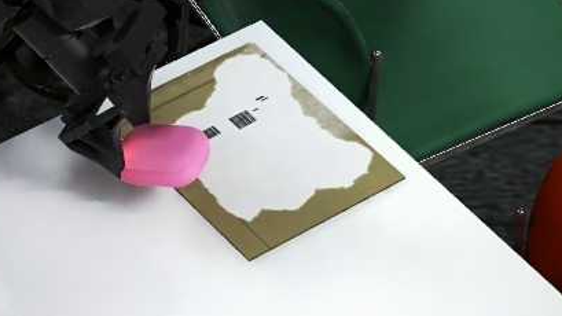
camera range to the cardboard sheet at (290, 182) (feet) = 10
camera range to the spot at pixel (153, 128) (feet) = 9
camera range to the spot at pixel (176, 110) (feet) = 10
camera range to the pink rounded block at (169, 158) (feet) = 9
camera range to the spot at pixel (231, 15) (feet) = 11
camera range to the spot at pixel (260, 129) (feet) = 10
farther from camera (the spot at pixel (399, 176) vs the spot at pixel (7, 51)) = spot at pixel (7, 51)
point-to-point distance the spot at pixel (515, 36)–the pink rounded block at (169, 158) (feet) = 3
